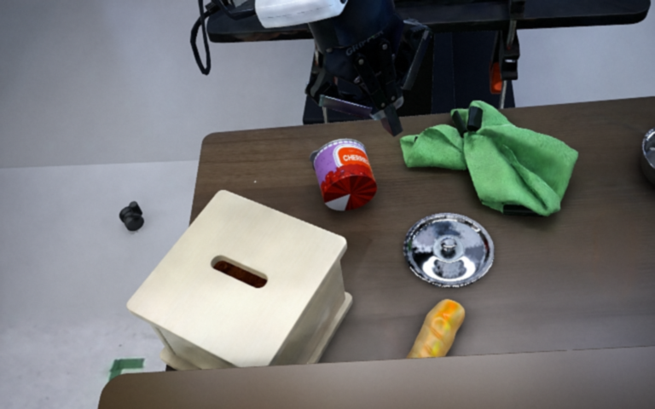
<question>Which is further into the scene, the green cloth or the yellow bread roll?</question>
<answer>green cloth</answer>
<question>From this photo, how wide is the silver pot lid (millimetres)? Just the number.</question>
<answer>98</answer>
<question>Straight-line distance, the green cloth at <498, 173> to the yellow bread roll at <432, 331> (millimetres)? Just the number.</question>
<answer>213</answer>
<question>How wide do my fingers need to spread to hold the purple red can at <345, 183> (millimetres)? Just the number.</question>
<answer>62</answer>
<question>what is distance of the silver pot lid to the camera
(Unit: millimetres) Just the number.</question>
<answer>675</answer>
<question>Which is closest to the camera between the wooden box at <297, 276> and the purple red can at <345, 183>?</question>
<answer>wooden box</answer>
